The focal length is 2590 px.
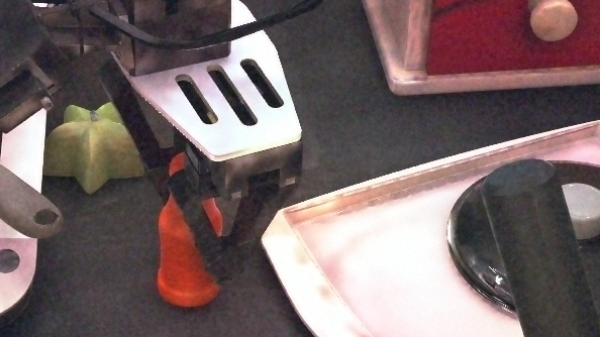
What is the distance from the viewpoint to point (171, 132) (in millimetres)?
1296

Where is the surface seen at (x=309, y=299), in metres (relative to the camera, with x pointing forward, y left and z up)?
(1.184, -0.004, -0.060)

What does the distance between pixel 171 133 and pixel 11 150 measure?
0.331 ft

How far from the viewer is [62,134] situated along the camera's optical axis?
1250 mm

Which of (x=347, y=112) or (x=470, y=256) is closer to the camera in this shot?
(x=470, y=256)

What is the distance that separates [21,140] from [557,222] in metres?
0.502

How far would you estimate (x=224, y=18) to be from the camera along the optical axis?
1094 mm

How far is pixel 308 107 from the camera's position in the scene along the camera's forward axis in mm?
1318

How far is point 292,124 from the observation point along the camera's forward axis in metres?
1.073

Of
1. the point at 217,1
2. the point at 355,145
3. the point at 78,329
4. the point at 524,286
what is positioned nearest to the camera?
the point at 524,286

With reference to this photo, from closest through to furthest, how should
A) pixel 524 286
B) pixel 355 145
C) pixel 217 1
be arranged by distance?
1. pixel 524 286
2. pixel 217 1
3. pixel 355 145

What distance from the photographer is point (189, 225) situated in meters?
1.108

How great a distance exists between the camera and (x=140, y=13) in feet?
3.526

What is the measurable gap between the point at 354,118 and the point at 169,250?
0.174 meters

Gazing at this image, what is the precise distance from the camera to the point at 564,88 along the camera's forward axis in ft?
4.402

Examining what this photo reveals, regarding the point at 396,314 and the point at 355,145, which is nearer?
the point at 396,314

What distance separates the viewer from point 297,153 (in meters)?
1.074

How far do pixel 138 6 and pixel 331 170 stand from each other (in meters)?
0.233

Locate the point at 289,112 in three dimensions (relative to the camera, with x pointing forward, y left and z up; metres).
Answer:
(1.079, 0.004, 0.023)

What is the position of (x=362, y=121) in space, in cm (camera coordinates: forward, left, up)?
(131.1, -3.1, 2.4)

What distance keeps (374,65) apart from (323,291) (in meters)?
0.197

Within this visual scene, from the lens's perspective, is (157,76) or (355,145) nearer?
(157,76)
